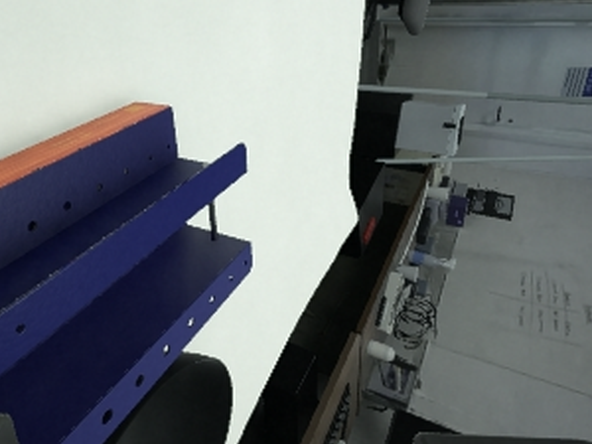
Question: In this picture, how far from the camera is the blue block at (87, 283)?
Answer: 16.7cm

Question: How far does the camera sit from pixel (8, 93)?
Answer: 19.6cm

Question: Calculate the distance from pixel (225, 403) to the blue block at (87, 283).
Answer: 21.5cm

Question: is pixel (103, 340) behind pixel (225, 403) depth-wise
Write 1 for yes and 0 for no.
Answer: 0

Question: Give me the range from the camera to pixel (56, 320).
Answer: 15.7cm

Question: Tell me if pixel (26, 375) is farther away than pixel (75, 119). Write 1 for yes and 0 for no.
Answer: 0

Question: I'd like the distance from the camera to pixel (6, 87).
Answer: 19.4cm

